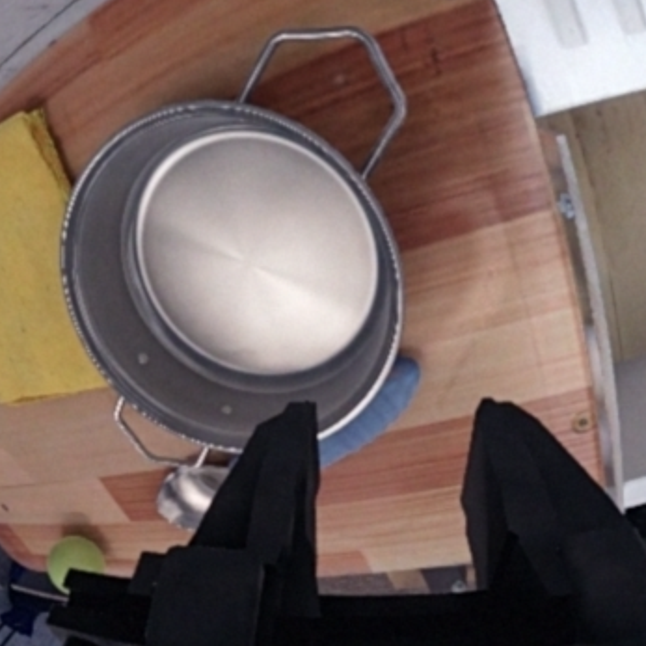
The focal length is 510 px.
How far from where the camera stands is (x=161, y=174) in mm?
148

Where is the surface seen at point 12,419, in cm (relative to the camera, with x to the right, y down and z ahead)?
(-16.0, 4.9, 22.5)

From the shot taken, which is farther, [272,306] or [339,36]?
[272,306]

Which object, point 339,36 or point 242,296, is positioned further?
point 242,296

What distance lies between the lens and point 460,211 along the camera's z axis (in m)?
0.13

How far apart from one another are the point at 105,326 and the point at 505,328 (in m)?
0.12

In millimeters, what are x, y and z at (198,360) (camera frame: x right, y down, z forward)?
(-44, 13, 174)

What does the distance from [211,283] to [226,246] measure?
14 millimetres

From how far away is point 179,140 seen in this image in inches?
5.47

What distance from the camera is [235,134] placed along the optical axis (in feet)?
0.45

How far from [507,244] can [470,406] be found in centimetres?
5.6

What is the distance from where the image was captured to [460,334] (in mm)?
149

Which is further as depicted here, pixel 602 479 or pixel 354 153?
pixel 602 479

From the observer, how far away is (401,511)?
0.19m

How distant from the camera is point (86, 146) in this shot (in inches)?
5.90

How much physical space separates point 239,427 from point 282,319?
36 millimetres

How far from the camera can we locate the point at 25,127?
142 mm

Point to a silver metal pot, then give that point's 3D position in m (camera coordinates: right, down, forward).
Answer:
(179, 302), at (-0.048, -0.007, 0.166)
